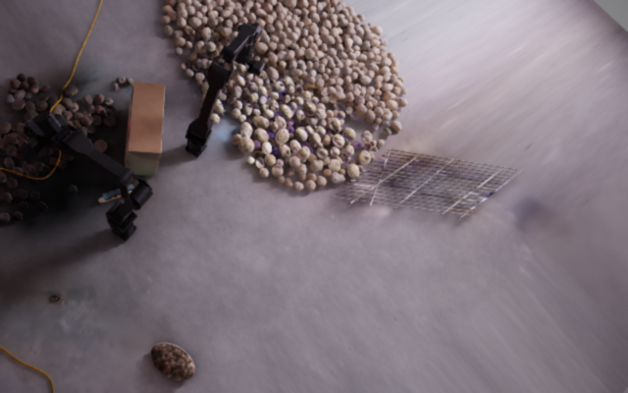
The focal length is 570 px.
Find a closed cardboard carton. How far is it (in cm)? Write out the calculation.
Pixel: (150, 107)
Endpoints: (141, 174), (149, 82)
Span in the image = sqrt((149 - 141)^2 + (174 - 82)^2) = 92 px
Actual span ≈ 36.5 cm
Distance = focal length * actual span / span in the image = 570 * 36.5 / 92 = 226.1 cm
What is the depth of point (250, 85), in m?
2.52
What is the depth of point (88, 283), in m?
2.03
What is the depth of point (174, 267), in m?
2.13
